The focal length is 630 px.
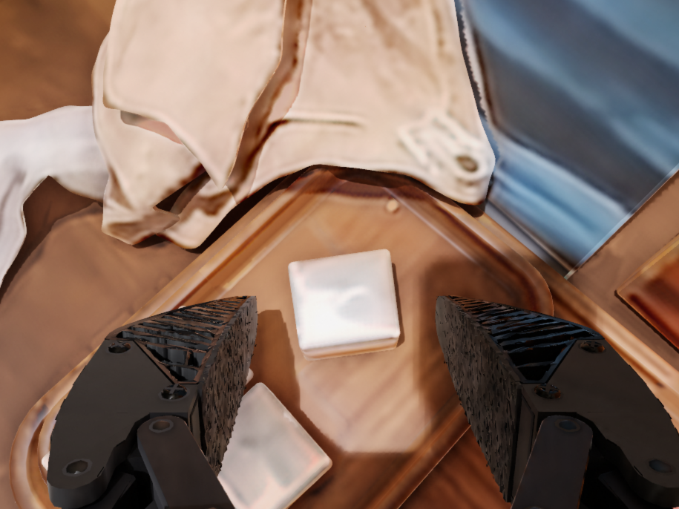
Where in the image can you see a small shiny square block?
(330, 312)

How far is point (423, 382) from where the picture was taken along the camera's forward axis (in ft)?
0.661

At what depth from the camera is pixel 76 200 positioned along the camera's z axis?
0.241 meters

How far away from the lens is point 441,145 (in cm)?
20.2

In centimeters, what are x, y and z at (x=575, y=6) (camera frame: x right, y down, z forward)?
(6.1, -6.4, 16.4)

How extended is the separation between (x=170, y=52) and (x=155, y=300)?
0.082 m

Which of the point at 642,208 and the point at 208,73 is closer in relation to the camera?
the point at 208,73

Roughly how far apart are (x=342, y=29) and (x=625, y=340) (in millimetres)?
139

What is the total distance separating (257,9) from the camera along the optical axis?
193 millimetres

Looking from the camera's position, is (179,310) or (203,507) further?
(179,310)

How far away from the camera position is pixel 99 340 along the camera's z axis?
0.728ft

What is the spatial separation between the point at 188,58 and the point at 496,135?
0.328ft

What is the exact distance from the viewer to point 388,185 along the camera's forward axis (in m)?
0.225

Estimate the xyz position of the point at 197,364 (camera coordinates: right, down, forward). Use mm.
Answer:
(-30, 23, 133)

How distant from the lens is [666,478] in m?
0.094

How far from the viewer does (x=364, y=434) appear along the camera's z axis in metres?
0.197

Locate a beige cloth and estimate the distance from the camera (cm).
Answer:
(205,91), 19.3 cm

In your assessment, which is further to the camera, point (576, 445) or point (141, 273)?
point (141, 273)

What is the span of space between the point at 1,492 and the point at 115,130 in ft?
0.412
